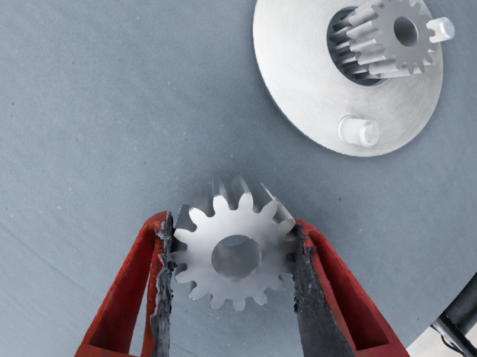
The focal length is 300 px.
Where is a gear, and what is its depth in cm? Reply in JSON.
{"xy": [216, 221], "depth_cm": 8.7}
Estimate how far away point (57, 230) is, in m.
0.187
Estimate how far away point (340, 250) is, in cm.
18.9
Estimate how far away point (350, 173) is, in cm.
17.3
